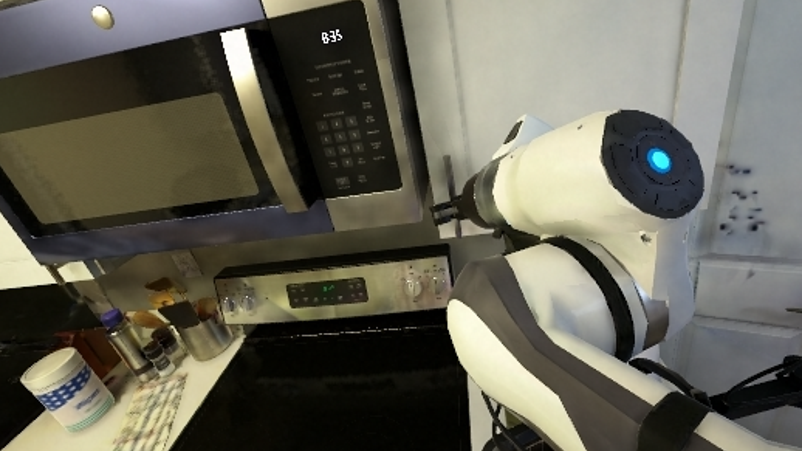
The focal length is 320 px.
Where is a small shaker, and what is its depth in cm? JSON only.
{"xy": [155, 352], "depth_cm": 100.1}
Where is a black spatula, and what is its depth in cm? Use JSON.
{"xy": [183, 318], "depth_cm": 95.6}
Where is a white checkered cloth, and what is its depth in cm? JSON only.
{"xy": [149, 425], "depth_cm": 88.8}
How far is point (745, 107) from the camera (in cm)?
73.9
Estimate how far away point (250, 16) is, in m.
0.42
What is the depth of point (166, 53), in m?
0.45
